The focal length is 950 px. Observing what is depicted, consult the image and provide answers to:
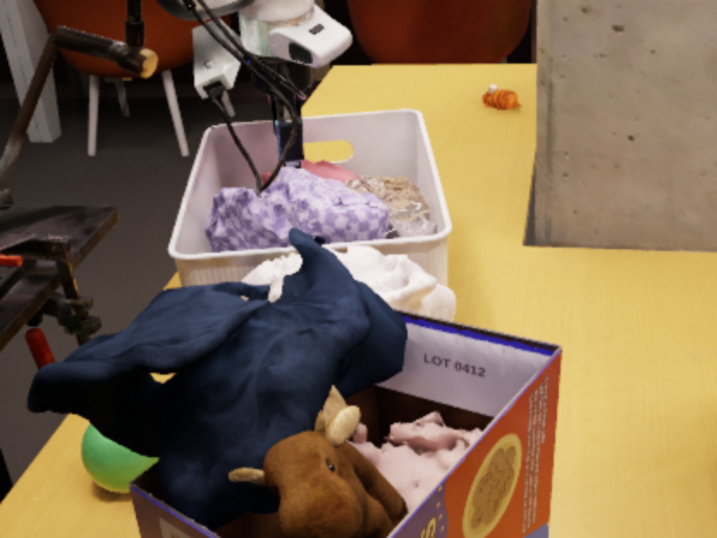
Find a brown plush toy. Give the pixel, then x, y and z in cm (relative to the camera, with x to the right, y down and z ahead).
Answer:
(320, 463), at (-2.0, 10.2, 50.3)

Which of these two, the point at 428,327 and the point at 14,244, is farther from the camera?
the point at 14,244

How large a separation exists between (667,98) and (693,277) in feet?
0.722

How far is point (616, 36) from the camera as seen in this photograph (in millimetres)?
1110

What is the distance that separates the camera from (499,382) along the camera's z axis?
677 mm

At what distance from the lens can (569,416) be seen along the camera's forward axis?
0.948 meters

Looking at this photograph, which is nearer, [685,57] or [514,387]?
[514,387]

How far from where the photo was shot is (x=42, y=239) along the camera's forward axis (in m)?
1.097

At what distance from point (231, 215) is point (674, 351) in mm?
512

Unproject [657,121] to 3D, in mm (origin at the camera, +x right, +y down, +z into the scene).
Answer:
(363, -179, 1148)

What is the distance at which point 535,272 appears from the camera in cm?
120.2

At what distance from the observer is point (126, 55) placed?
1.325m

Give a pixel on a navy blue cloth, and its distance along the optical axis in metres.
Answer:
[274, 363], 0.539 metres

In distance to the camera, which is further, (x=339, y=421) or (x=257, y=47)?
(x=257, y=47)

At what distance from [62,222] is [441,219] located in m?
0.526

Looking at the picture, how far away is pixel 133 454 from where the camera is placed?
0.867 meters

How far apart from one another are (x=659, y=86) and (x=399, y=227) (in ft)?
1.166

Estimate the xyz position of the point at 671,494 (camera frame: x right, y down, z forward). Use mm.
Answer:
(277, 199, 843)

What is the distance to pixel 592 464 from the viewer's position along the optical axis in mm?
884
